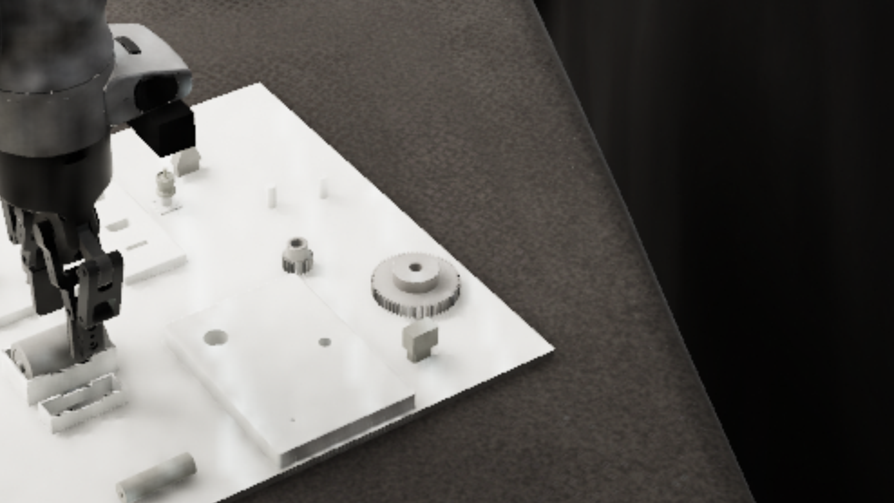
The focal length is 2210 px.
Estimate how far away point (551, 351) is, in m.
1.49
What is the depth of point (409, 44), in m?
1.80
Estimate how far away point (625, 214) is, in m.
1.62
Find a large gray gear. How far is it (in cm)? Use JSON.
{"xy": [413, 288], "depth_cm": 151.6}
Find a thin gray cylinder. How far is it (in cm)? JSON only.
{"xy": [123, 491], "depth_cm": 135.6}
